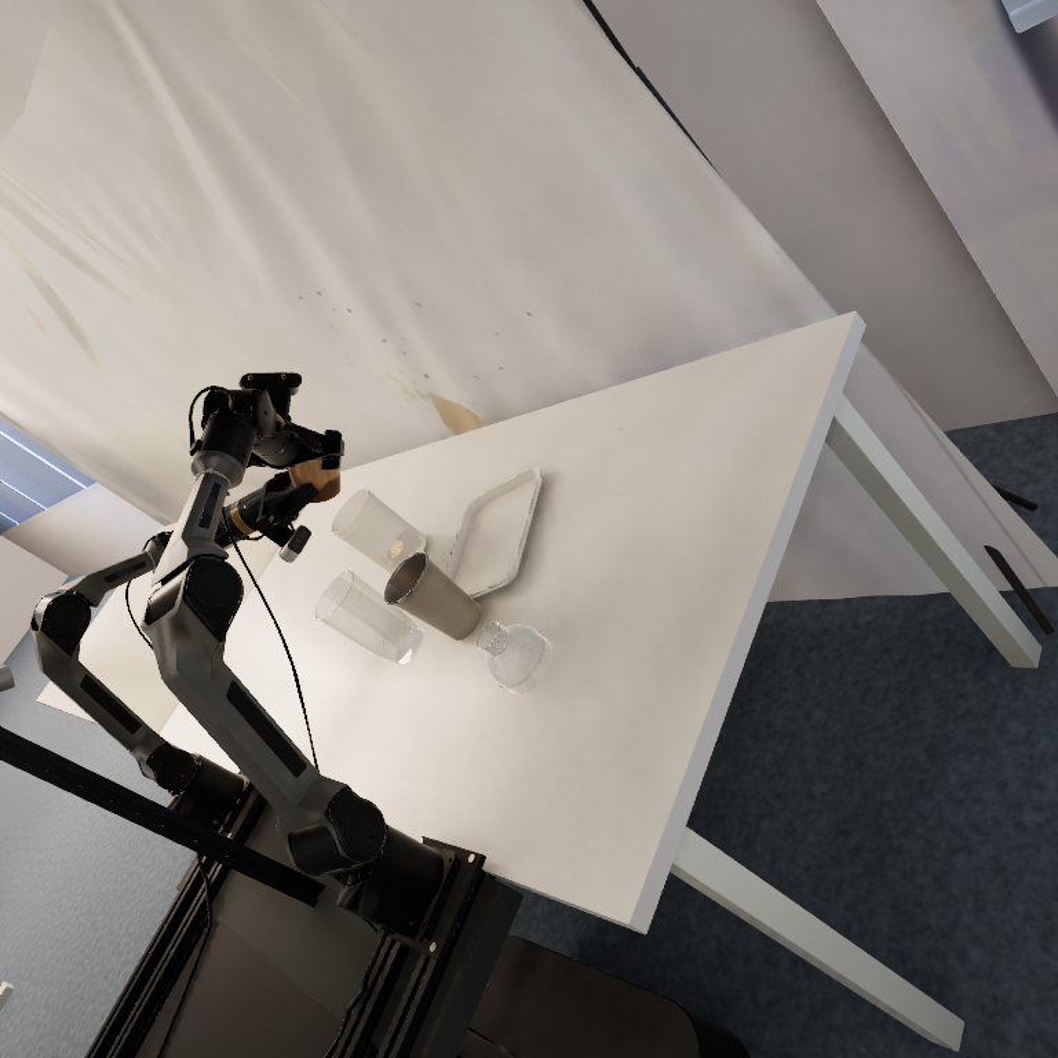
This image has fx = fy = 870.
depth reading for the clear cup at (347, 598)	4ft
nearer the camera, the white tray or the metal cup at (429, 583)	the metal cup
